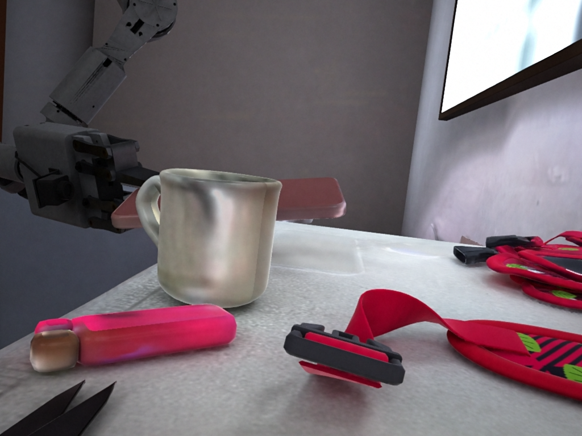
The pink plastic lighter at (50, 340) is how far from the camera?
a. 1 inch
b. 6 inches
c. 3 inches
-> b. 6 inches
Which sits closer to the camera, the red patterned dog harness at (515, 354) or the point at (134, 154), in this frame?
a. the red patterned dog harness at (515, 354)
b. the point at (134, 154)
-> a. the red patterned dog harness at (515, 354)
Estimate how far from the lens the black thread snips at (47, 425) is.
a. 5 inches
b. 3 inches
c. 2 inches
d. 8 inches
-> a. 5 inches
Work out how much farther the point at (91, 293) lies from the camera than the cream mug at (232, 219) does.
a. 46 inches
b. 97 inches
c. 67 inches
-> a. 46 inches
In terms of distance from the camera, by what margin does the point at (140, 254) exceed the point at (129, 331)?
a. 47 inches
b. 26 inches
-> a. 47 inches
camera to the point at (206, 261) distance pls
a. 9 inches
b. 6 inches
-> a. 9 inches
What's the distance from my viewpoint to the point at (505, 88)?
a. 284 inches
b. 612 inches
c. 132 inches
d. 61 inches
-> d. 61 inches
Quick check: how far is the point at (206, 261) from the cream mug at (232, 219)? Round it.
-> 1 inch.
